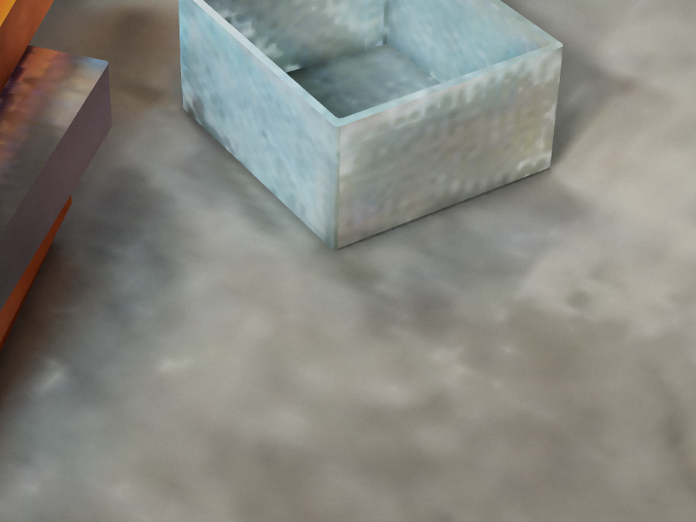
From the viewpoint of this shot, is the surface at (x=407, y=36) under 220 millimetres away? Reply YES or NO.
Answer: NO
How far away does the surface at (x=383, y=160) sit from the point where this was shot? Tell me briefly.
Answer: I'd say 417 millimetres.
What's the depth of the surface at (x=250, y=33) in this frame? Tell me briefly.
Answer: Its depth is about 451 millimetres.
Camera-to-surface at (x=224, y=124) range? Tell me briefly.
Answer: About 442 millimetres.
